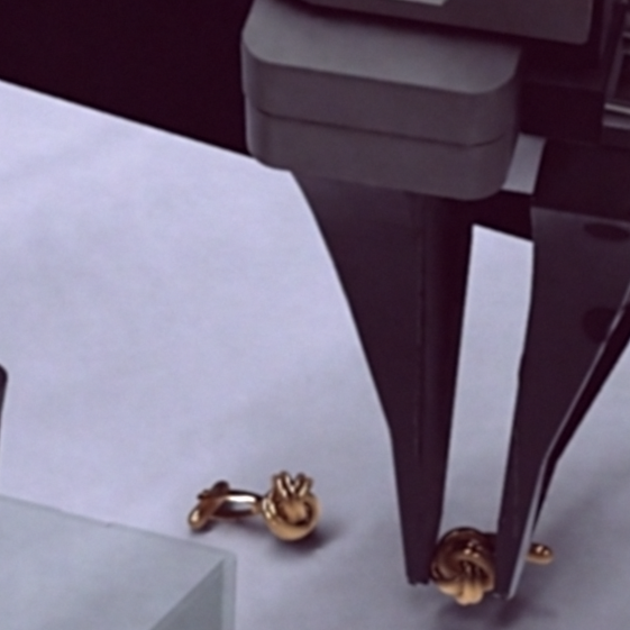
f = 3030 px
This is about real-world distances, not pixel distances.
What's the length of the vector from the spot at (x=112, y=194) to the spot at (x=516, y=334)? approx. 12.8 centimetres
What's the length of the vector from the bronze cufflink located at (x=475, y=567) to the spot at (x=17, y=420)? approx. 13.1 centimetres
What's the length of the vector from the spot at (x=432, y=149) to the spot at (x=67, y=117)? approx. 39.6 centimetres
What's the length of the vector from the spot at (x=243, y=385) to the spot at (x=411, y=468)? approx. 12.7 centimetres
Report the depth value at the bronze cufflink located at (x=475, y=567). approx. 58.9 centimetres
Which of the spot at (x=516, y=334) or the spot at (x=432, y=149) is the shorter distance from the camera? the spot at (x=432, y=149)
